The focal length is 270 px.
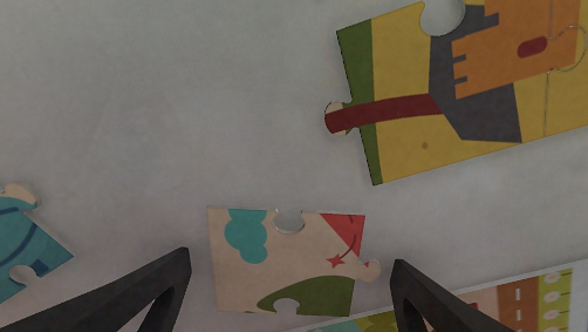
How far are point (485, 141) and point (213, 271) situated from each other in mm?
111

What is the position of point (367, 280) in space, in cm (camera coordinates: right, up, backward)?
(3.1, -4.8, -11.0)

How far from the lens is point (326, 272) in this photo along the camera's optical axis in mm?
109

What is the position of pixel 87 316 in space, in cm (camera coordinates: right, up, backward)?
(-4.5, -3.3, -6.1)

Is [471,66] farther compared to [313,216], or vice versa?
[313,216]

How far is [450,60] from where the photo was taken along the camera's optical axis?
7.7 centimetres

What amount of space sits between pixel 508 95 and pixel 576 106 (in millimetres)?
22

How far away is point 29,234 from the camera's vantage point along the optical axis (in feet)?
0.35

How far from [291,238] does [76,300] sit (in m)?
0.06

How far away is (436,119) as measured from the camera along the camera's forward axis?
8.4 centimetres

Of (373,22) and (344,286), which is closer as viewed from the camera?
(373,22)

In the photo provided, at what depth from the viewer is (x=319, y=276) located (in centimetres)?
11.0

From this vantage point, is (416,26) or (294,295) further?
(294,295)

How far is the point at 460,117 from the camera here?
0.273 ft

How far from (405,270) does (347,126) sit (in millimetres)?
56

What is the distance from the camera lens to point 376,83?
0.265ft

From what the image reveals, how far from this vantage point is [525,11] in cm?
7.2

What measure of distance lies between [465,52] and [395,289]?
8.6 centimetres

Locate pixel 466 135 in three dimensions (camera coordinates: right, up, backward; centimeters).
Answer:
(5.6, 1.0, -8.5)

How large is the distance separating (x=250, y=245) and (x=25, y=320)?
0.06 m

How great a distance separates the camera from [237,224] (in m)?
0.10
